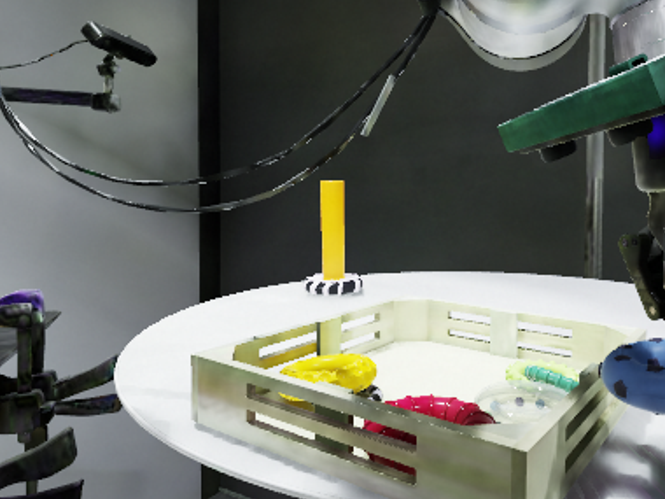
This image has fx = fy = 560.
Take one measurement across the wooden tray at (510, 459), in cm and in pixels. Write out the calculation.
Actual size ≈ 30.6 cm
Edges: (191, 383), (603, 442)
Size in the image = √((603 − 191)² + (442 − 383)²) = 416 px
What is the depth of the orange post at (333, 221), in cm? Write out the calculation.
Actual size ≈ 19.0 cm
Edges: (333, 180), (333, 295)
Size in the image = 295 − 180 = 115 px
Distance = focal length × actual size / size in the image = 560 × 19.0 / 115 = 92.5 cm
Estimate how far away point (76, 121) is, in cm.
175.3
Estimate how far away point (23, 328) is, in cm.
62.6
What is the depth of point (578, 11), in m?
0.344
